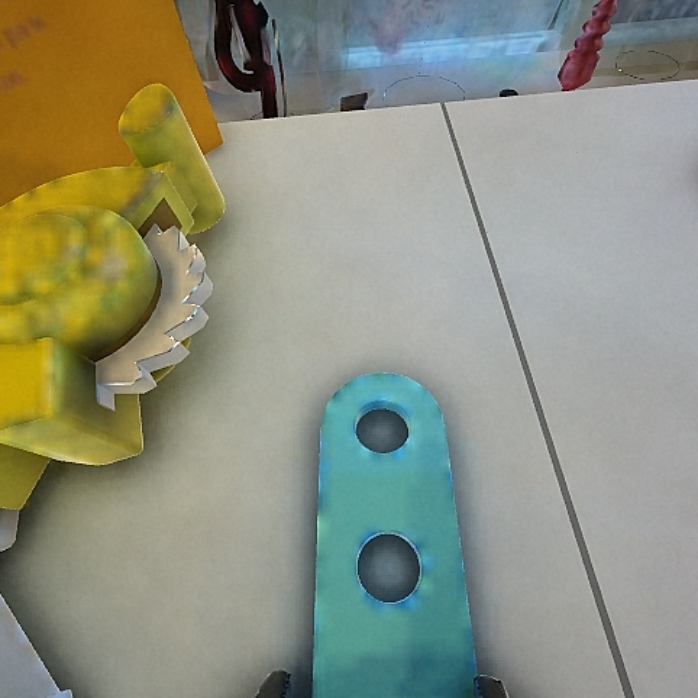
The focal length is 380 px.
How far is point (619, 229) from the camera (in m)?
0.14
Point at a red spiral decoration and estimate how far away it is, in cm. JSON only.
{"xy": [585, 47], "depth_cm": 74.1}
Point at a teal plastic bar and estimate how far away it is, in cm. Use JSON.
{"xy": [416, 678], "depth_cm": 7.9}
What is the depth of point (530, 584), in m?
0.09
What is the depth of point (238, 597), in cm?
9.4
